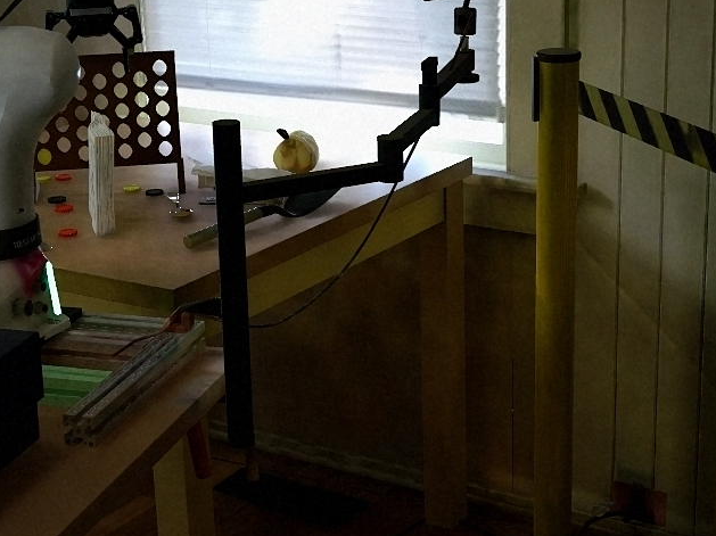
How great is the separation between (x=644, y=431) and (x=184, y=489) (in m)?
1.015

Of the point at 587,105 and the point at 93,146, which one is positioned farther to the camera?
the point at 93,146

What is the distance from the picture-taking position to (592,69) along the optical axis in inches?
112.88

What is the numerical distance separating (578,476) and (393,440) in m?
0.428

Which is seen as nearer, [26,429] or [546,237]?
[26,429]

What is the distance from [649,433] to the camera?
9.878 ft

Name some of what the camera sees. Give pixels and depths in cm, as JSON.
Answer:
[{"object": "brown game rack", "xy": [63, 159], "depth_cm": 278.6}, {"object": "white folded napkin", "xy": [108, 146], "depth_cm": 251.6}]

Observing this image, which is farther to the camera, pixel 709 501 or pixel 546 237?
pixel 709 501

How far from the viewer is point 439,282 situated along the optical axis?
3010mm

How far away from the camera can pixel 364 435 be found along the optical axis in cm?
339.0

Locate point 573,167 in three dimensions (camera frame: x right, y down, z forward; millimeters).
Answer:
(332, -155, 2464)

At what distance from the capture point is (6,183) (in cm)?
199.0

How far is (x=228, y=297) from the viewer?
1750mm

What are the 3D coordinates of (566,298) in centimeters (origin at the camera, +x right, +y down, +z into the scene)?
(33.0, 4.9, 252.4)

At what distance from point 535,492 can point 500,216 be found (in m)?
0.609

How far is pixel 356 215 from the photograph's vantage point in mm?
2673

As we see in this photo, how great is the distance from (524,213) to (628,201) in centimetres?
20.8

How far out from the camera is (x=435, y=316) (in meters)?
3.037
